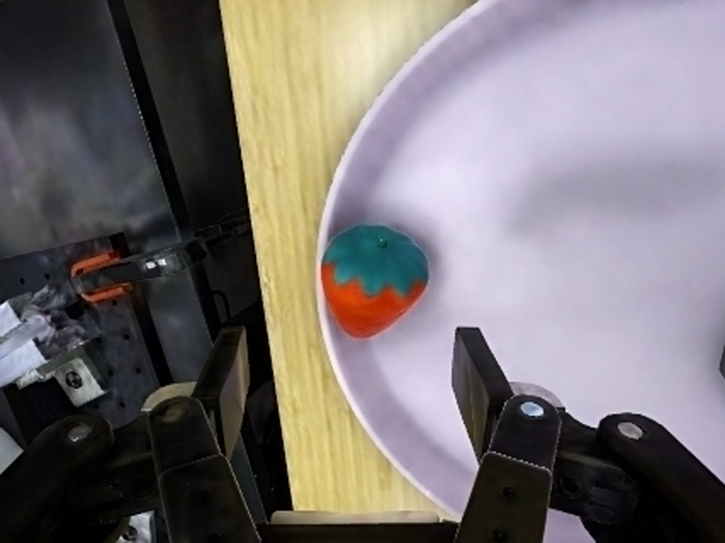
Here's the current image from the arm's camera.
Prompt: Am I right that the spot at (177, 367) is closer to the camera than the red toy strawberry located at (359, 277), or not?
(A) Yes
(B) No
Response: B

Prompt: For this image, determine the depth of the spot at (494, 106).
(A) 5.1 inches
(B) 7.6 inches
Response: B

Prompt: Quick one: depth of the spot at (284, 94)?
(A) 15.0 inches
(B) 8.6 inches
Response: B

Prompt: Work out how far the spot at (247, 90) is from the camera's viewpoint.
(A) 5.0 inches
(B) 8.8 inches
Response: B

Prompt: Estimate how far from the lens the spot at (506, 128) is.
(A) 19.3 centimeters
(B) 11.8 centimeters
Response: A

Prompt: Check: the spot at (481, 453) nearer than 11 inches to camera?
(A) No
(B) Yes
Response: B

